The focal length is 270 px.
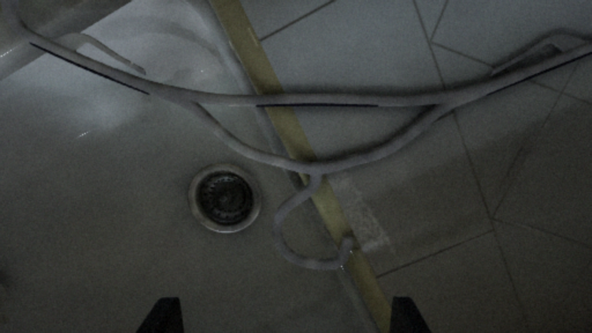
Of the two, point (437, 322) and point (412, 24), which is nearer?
point (412, 24)

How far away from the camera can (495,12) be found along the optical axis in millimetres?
189

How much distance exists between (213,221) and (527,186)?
0.387 meters

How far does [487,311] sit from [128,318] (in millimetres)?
523

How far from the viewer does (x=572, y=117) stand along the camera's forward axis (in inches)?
8.16

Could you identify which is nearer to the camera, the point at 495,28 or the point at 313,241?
the point at 495,28

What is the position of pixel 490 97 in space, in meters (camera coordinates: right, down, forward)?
(0.145, -0.051, 0.204)

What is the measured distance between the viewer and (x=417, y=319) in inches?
3.76

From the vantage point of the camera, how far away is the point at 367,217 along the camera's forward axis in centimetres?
22.8

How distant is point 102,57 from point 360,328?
16.58 inches

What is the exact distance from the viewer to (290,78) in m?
0.200

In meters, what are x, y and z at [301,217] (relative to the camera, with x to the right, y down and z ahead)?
(0.008, 0.078, 0.416)

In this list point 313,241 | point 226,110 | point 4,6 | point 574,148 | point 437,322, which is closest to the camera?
point 4,6

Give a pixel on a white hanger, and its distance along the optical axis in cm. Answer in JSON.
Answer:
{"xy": [577, 50], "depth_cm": 18.9}

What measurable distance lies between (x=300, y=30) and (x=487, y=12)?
130mm

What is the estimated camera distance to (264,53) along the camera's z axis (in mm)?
196

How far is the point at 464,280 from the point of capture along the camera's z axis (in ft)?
0.798

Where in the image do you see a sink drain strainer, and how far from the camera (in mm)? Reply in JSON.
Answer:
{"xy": [222, 193], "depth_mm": 435}

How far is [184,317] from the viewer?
18.30 inches
